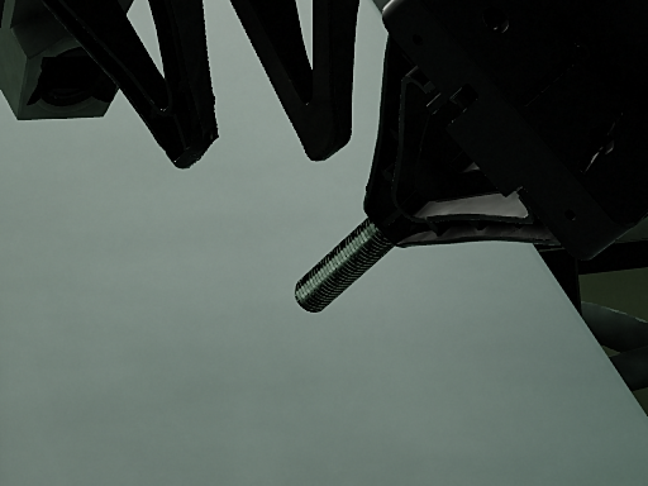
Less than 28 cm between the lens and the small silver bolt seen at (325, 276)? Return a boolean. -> False
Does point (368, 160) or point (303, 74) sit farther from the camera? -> Point (368, 160)
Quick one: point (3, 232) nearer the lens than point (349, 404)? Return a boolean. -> False
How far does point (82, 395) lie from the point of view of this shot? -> 92.8 cm
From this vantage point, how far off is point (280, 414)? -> 90.8 cm
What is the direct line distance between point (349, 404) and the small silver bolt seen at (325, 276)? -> 32.6 cm
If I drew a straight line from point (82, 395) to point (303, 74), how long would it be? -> 33.1 cm
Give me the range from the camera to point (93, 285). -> 102.0 cm
